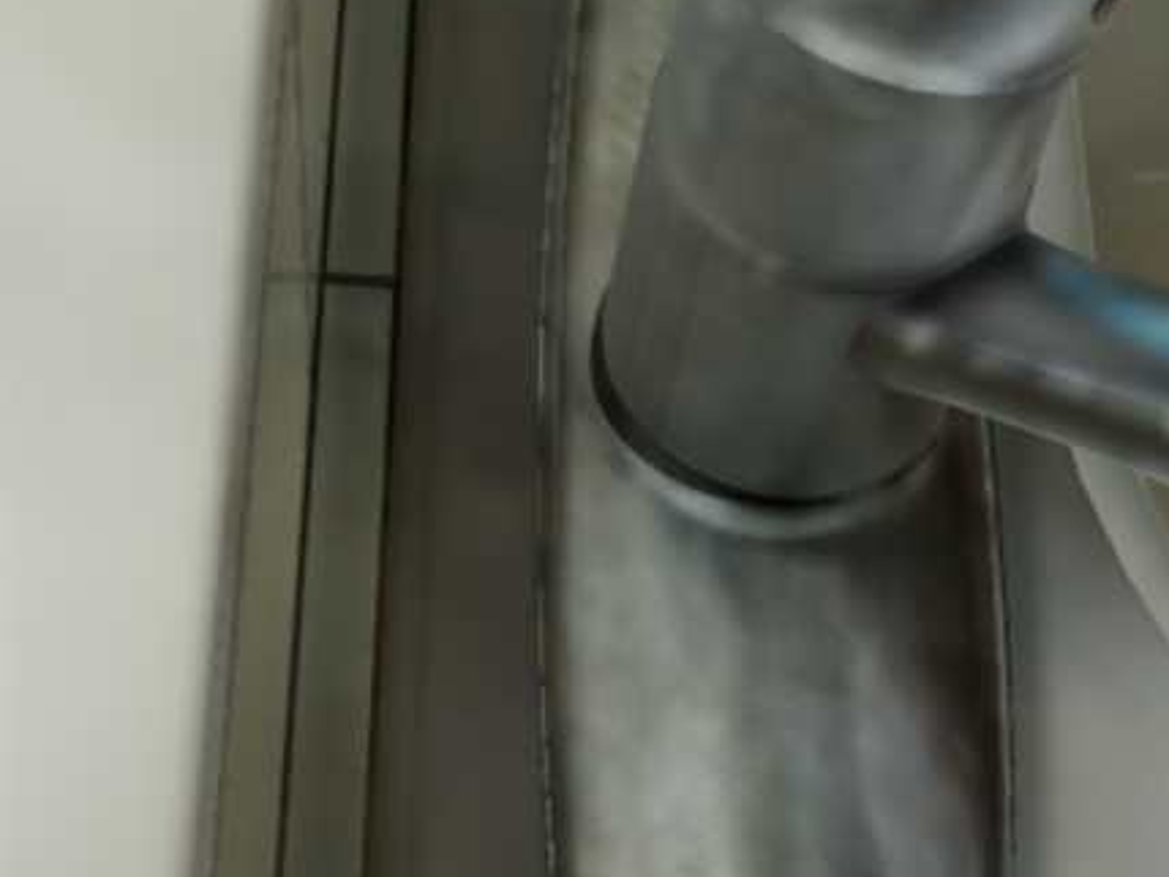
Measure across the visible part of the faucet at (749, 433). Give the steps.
Actual size ~ 6.3 cm
Endpoints: (534, 418), (994, 451)
Apparent size = sqrt((994 - 534)**2 + (451 - 418)**2) = 461 px
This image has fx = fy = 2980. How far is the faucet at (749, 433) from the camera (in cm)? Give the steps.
Depth = focal length * actual size / apparent size = 2980 * 6.3 / 461 = 40.7 cm
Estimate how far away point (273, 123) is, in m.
0.325
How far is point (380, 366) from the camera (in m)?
0.410
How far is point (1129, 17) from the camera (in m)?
0.687
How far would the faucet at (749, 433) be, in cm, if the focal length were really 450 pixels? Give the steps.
Depth = focal length * actual size / apparent size = 450 * 6.3 / 461 = 6.1 cm
